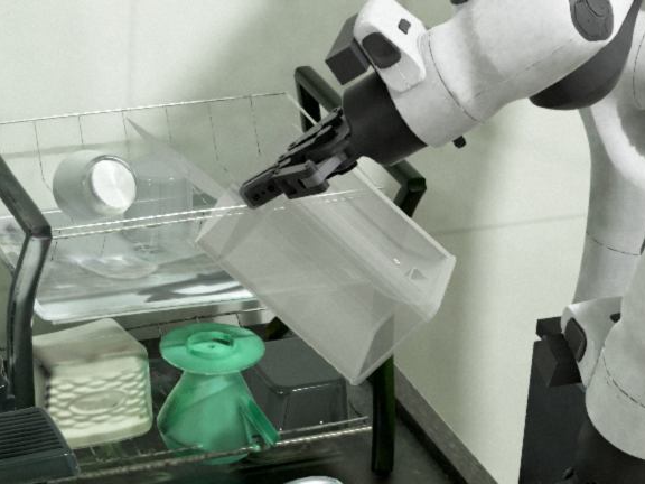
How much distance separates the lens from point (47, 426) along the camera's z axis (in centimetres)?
207.8

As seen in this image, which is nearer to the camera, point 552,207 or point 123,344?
point 123,344

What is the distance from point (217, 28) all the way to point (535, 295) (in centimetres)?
58.0

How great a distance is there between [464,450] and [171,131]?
0.48 m

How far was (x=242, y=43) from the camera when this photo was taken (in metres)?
2.78

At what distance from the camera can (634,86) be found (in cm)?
246.8

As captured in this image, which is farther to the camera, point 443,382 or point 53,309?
point 443,382

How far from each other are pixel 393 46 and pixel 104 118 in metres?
0.79

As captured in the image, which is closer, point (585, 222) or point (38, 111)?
point (38, 111)

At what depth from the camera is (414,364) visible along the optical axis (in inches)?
120.65

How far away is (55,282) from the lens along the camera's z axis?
256.0cm

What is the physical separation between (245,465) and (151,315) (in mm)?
295

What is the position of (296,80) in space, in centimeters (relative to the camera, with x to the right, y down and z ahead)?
(-2.9, -17.7, 276.9)

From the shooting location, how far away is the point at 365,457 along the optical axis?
2.69 metres

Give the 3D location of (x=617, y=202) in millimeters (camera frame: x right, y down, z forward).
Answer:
(293, -39, 2520)

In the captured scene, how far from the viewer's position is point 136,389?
101.71 inches

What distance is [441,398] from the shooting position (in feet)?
10.18
